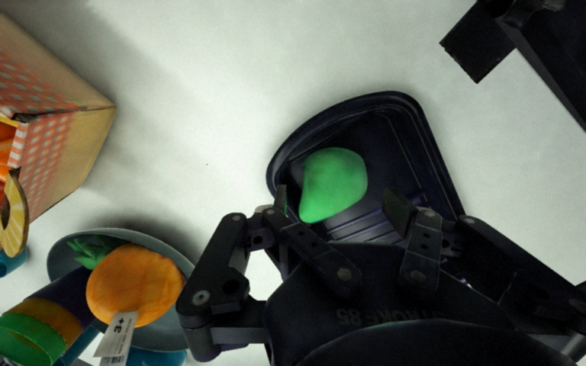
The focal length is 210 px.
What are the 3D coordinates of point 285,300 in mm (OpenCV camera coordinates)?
(-2, 40, 71)

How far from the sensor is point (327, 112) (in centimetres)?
17.5

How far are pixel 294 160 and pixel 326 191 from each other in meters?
0.07

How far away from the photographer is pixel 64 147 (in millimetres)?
194

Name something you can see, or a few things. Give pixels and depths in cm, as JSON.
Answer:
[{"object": "green toy produce", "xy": [324, 191], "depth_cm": 16.8}, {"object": "orange plush pineapple", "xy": [114, 292], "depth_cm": 20.6}, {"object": "amber cup", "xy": [37, 311], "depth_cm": 22.6}]

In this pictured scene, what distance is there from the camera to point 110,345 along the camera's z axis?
18.4 cm

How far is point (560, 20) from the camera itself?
0.517 ft

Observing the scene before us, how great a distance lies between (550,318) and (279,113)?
0.681 feet

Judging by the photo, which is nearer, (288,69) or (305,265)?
(305,265)

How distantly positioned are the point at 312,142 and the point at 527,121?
0.636 ft

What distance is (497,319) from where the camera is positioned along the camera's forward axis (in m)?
0.07

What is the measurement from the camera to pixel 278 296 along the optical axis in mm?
72

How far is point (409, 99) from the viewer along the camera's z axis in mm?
164

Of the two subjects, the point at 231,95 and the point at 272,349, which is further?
the point at 231,95

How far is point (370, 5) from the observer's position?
0.17 m

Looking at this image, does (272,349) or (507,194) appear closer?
(272,349)

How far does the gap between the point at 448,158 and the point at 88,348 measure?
2.553ft

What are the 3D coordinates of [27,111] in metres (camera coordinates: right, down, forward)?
(-0.179, -0.048, 0.139)
